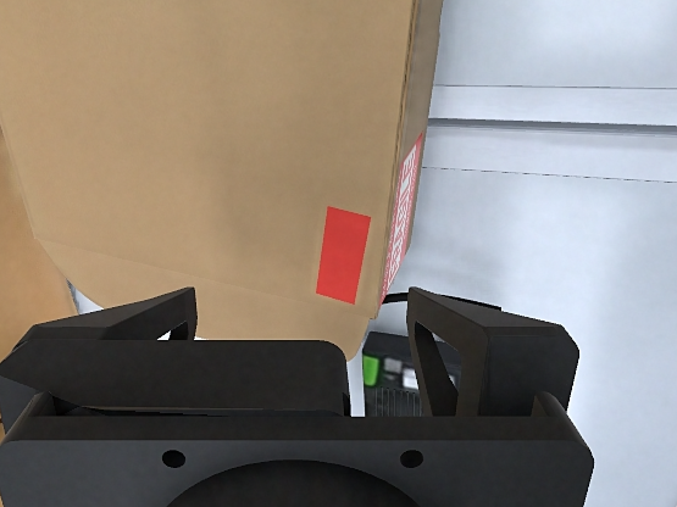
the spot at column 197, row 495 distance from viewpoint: 0.092 m
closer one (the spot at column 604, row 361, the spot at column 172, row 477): the spot at column 172, row 477
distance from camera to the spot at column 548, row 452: 0.096 m
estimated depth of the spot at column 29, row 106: 0.259 m
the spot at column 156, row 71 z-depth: 0.229 m
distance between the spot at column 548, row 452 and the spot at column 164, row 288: 0.253 m
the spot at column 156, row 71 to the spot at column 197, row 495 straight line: 0.188 m
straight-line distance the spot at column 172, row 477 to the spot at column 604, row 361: 0.305 m
